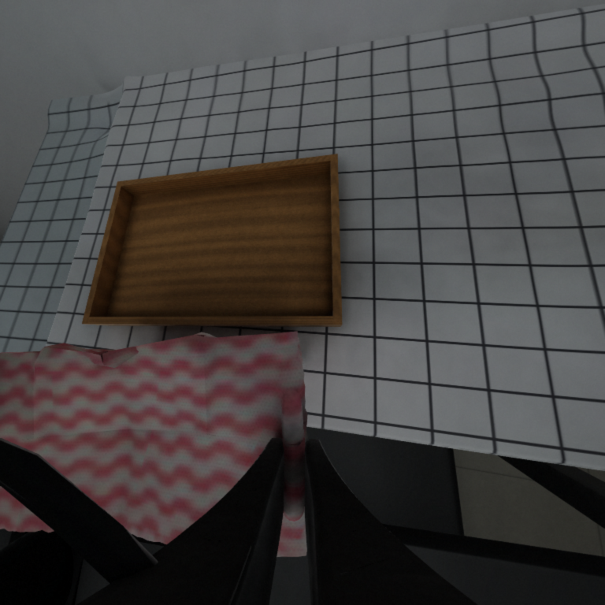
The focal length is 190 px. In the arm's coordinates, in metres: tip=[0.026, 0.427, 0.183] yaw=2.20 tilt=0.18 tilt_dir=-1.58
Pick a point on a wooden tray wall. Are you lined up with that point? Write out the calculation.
Wooden tray wall: pixel (116, 230)
Going straight down, the gripper lands at: (314, 393)
Offset right in the image ≈ -0.251 m
Offset up in the image ≈ 0.192 m
Image right, in the arm's axes = (cos(yaw), sin(yaw)) = (cos(2.20), sin(2.20)) = (-0.589, 0.808)
Image up, in the arm's axes = (-sin(yaw), cos(yaw)) = (-0.808, -0.589)
Move = offset right × image right + offset up × image up = -0.251 × (-0.589, 0.808) + 0.192 × (-0.808, -0.589) = (-0.007, -0.316) m
Target = tip + move = (0.026, 0.427) + (-0.007, -0.316) = (0.019, 0.111) m
Length of the move = √((-0.007)² + (-0.316)²) = 0.316 m
Lined up (within 0.02 m)? 0.316 ≥ 0.02, so no
